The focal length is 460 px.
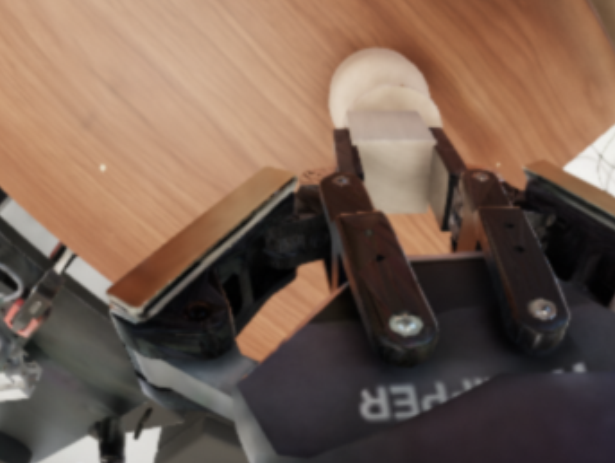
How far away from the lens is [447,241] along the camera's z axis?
278mm

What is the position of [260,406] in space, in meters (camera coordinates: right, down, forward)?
(-0.008, 0.028, 0.070)

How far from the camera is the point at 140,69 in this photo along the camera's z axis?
21.7 cm

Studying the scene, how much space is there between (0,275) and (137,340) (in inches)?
13.00

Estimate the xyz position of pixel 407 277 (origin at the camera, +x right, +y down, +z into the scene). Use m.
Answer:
(0.018, 0.009, 0.084)

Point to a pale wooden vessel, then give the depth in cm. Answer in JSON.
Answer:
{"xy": [372, 70], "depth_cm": 18.9}

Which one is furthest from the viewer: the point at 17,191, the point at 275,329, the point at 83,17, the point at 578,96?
the point at 275,329

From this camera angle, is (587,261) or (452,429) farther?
(587,261)

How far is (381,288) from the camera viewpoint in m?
0.083

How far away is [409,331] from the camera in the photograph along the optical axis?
7.4 cm

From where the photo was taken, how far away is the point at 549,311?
0.073m

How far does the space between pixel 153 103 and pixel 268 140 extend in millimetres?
65

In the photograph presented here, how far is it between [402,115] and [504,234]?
0.276 feet

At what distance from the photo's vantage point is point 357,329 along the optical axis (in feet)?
0.273

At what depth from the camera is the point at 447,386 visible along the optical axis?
0.071 metres

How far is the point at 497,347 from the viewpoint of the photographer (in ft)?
0.250

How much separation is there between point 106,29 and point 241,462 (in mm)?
1489

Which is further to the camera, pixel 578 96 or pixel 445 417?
pixel 578 96
